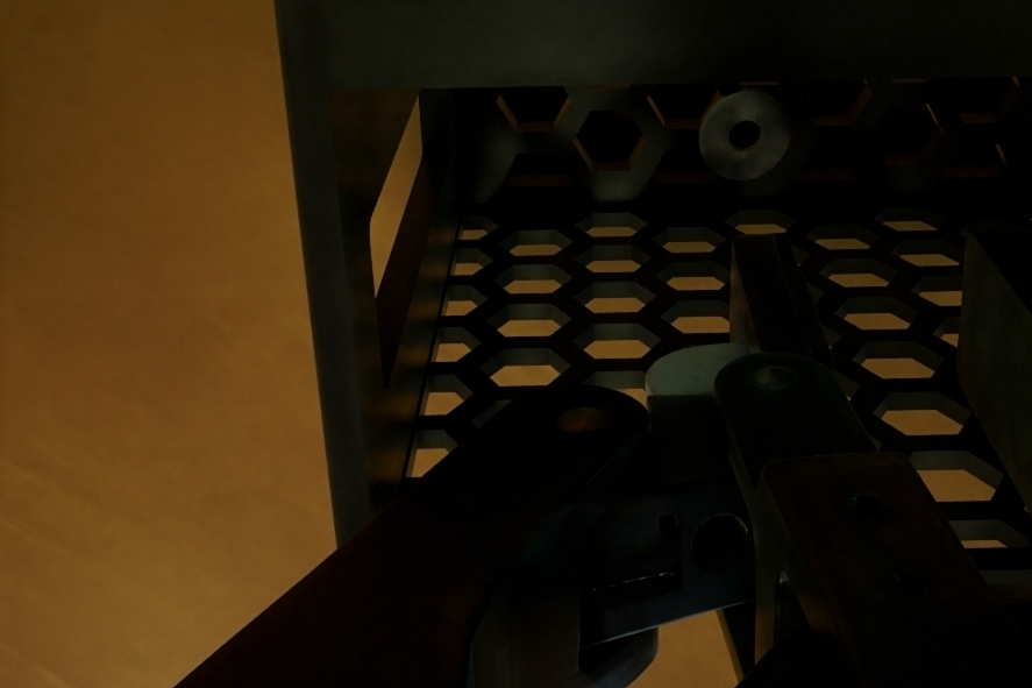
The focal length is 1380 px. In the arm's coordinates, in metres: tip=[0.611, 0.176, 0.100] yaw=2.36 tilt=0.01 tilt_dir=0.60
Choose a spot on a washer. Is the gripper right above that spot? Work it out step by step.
Washer: at (714, 144)
Going straight down, the gripper lands at: (761, 57)
Gap right in the image ≈ -0.010 m
Gap up in the image ≈ -0.016 m
Image right, in the arm's axes = (cos(yaw), sin(yaw)) = (cos(2.36), sin(2.36)) = (-0.710, 0.704)
Image up, in the arm's axes = (-sin(yaw), cos(yaw)) = (-0.704, -0.710)
Move = gap right · image right + gap up · image up = -0.010 · (-0.710, 0.704) + (-0.016) · (-0.704, -0.710) = (0.018, 0.004) m
Target = tip + move = (0.611, 0.176) + (0.018, 0.004) = (0.629, 0.180) m
Length of the move = √(0.018² + 0.004²) = 0.018 m
Lined up (within 0.02 m)? 0.018 < 0.02, so yes
